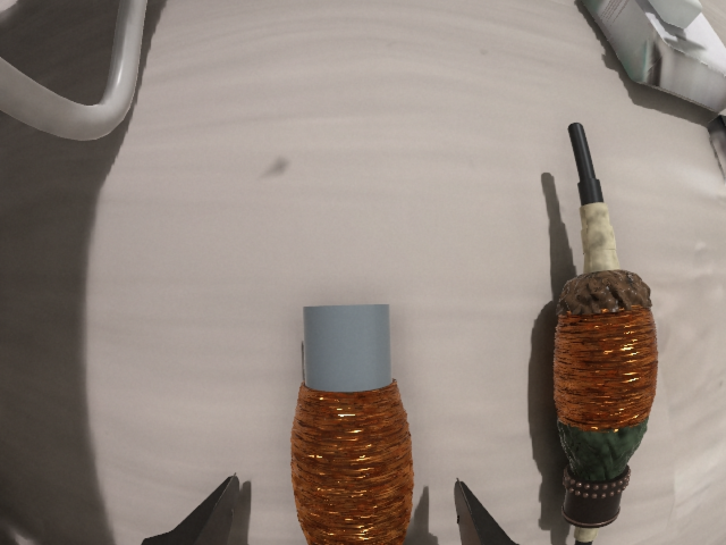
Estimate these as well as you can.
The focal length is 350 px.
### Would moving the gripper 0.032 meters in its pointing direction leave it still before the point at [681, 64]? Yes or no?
Yes.

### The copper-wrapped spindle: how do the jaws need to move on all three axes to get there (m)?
0.077 meters to the right, 0.046 meters up, 0.008 meters forward.

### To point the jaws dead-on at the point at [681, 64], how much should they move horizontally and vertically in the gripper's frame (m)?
0.176 meters to the right, 0.163 meters up.

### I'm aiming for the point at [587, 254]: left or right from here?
Right.

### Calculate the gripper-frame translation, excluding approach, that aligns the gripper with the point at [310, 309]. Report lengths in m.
0.008 meters to the left, 0.049 meters up.

